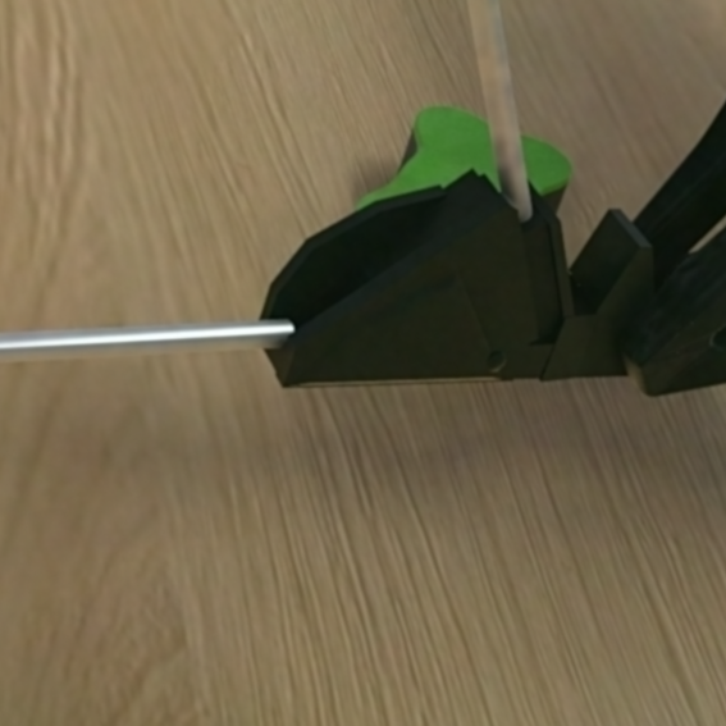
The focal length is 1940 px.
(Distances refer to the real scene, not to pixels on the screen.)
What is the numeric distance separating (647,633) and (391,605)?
2.00 inches

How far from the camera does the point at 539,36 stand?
0.57 metres

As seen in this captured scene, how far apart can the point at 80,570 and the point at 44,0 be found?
0.21 metres

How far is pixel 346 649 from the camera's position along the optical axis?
0.34 m

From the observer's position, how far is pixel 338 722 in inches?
12.97

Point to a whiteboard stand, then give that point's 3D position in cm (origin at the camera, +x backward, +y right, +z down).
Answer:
(521, 307), at (-33.2, 2.7, -0.9)

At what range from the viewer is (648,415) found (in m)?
0.43

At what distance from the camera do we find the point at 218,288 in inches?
16.65

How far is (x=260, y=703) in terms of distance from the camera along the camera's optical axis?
0.33m

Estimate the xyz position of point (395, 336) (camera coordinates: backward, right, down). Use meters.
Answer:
(-0.323, 0.005, -0.004)

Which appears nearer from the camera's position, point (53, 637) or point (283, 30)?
point (53, 637)

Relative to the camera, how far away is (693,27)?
0.60 m

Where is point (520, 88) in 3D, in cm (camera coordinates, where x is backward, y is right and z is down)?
(-53.6, 4.3, -7.5)

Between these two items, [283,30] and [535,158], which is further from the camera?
[283,30]

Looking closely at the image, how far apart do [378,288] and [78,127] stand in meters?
0.17

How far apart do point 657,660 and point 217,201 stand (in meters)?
0.15

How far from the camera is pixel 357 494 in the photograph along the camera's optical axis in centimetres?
37.9

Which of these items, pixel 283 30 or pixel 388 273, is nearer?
pixel 388 273
